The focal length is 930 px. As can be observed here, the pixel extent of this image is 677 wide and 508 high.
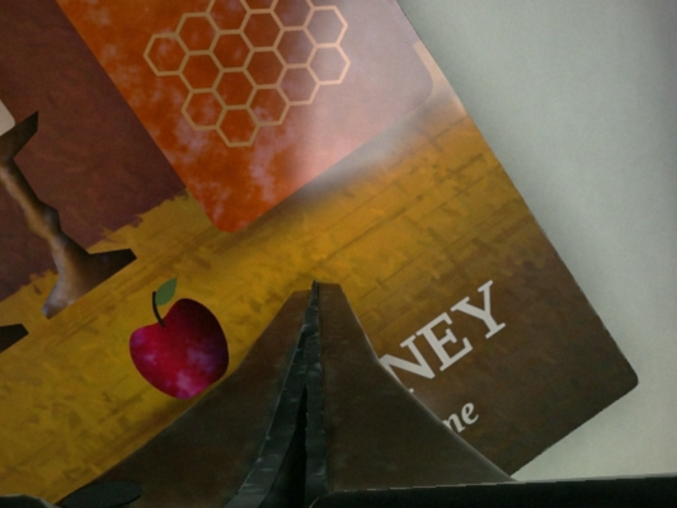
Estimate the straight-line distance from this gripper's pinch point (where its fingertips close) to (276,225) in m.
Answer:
0.021

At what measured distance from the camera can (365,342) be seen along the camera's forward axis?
0.115 meters

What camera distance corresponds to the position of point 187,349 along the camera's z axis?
16.1 centimetres

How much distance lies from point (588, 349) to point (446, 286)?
2.9 cm

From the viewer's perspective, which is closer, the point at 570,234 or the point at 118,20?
the point at 118,20

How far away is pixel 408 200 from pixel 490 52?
4.3cm

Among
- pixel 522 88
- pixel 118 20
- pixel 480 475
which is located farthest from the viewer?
pixel 522 88

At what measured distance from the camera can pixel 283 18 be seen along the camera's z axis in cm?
15.9

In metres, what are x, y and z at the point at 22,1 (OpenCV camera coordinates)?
(-0.052, -0.041, 0.152)

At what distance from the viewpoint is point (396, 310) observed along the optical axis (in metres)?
0.166

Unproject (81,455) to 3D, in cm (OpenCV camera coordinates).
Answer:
(-4.4, 3.4, 15.9)

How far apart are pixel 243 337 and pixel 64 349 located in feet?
0.099

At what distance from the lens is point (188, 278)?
0.525ft

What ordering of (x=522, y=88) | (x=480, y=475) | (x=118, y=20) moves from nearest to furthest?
(x=480, y=475) → (x=118, y=20) → (x=522, y=88)

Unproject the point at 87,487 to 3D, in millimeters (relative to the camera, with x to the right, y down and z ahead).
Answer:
(-21, 19, 78)

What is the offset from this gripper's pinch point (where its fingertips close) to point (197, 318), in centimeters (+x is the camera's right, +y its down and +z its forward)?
(-2.0, 0.8, 1.7)

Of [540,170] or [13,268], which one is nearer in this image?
[13,268]

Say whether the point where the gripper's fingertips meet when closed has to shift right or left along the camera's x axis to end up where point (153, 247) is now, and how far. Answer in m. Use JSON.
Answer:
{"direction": "left", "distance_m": 0.028}

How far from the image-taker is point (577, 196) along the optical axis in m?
0.196

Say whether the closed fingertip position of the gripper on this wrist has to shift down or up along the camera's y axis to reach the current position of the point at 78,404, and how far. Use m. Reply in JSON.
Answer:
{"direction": "down", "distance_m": 0.023}

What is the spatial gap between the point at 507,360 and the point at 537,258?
0.76 inches

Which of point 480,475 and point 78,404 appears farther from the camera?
point 78,404

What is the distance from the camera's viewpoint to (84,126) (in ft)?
0.509

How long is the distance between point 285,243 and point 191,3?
0.143ft

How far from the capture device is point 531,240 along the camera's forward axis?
16.8cm

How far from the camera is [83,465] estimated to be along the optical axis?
0.522 ft

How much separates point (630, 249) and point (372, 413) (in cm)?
12.3
